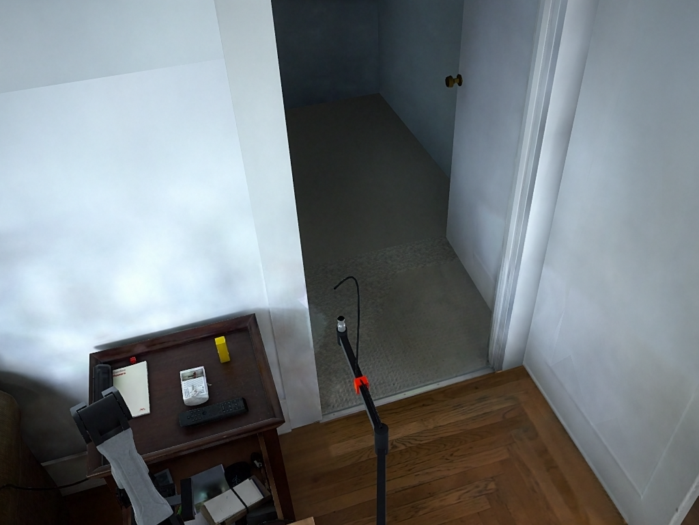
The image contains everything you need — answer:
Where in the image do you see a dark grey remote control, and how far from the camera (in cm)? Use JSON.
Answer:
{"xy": [235, 407], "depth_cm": 167.2}

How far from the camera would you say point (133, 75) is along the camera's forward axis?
141.7 cm

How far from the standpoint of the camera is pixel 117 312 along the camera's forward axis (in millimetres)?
1819

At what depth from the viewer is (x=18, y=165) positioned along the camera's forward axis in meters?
1.466

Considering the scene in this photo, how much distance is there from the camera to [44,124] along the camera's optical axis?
142.5 cm

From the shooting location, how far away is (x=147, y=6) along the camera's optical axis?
4.387ft

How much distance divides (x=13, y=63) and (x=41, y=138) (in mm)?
180

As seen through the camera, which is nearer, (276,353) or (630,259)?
(630,259)

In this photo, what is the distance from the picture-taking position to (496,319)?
243.7cm

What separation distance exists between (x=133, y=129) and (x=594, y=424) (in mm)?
1762

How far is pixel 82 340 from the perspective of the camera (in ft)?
6.052

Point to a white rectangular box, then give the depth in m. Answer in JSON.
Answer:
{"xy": [193, 383], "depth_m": 1.719}

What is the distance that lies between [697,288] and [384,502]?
0.996 metres

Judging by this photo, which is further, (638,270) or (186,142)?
(638,270)

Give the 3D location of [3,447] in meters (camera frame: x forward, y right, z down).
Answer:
(1.627, -0.916, 0.489)

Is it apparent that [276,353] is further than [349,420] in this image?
No

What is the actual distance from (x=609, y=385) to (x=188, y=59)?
63.02 inches

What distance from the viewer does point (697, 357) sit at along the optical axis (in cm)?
157.1

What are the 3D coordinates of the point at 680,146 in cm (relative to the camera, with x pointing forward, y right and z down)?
(147.3, 79.5, -27.8)
